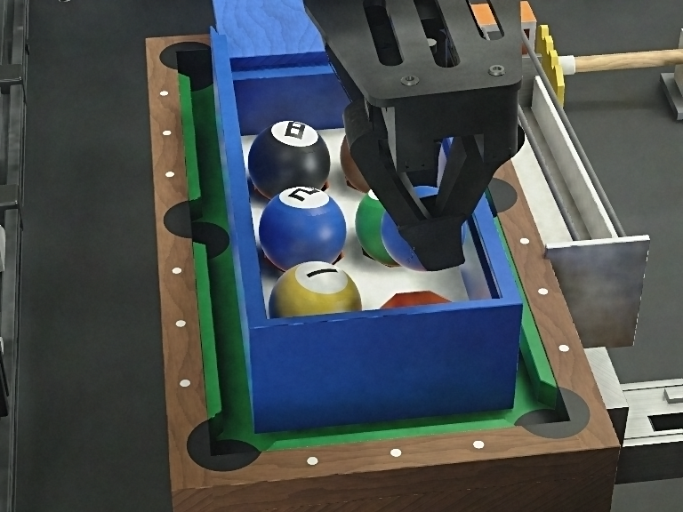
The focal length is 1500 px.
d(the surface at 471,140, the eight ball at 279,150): 0.15 metres.
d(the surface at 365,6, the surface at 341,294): 0.12 metres.
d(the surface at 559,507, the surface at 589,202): 0.18 metres.
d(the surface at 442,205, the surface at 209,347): 0.11 metres.
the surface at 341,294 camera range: 0.53 metres.
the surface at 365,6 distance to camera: 0.45 metres.
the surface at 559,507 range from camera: 0.52 metres.
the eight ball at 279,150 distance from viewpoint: 0.60 metres.
